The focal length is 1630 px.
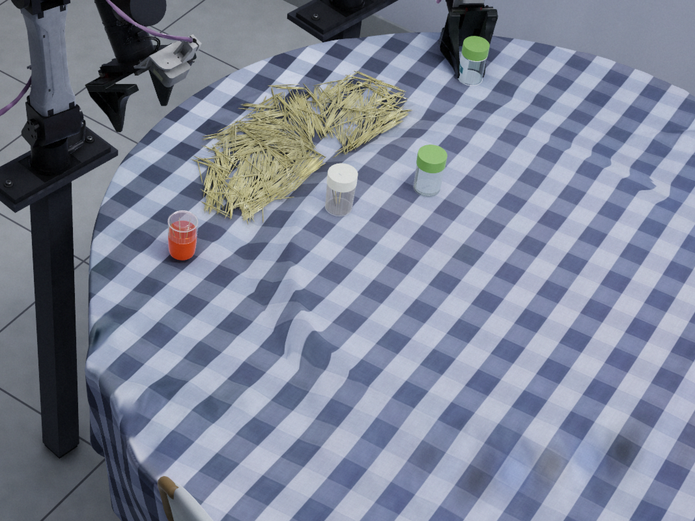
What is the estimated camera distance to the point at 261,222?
2.742 meters

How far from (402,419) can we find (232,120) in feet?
2.464

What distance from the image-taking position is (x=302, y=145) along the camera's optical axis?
9.475 feet

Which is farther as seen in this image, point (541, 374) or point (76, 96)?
point (76, 96)

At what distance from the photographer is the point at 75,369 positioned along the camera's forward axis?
3.142 m

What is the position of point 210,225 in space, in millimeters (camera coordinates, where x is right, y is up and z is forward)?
(-231, 58, 2728)

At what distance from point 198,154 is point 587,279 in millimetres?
713

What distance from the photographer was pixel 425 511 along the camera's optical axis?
2345mm

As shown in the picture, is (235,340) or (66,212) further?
(66,212)

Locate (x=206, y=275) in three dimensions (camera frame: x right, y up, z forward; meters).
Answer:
(-0.229, -0.024, 2.646)

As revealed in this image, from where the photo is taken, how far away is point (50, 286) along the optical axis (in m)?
2.936

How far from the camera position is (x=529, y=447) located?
2420mm

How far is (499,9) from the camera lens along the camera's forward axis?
13.430ft

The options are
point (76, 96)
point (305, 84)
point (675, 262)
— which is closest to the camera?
point (675, 262)

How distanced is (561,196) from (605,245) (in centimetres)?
13.3

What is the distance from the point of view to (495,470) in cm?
239.5

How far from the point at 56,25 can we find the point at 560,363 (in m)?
0.950
